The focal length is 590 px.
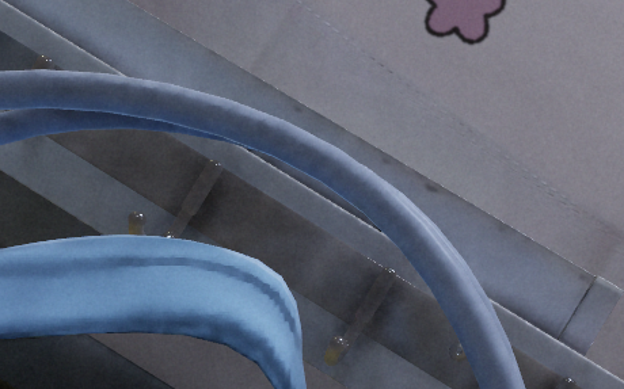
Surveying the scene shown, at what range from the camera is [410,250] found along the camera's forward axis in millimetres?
83

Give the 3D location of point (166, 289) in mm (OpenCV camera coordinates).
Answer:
(-22, 15, 97)

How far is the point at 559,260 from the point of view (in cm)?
22.4

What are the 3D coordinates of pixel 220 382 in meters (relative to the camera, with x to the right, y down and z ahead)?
(-0.082, 0.176, 0.549)

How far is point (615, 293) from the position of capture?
21.6 cm

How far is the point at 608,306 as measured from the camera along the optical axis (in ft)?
0.708

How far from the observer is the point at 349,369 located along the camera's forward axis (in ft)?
0.743

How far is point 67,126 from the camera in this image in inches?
4.94

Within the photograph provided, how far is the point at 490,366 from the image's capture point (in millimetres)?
75

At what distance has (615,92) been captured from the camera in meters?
0.506

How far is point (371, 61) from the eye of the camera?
563 millimetres

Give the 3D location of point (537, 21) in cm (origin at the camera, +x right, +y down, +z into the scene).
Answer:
(20.6, -15.5, 53.7)
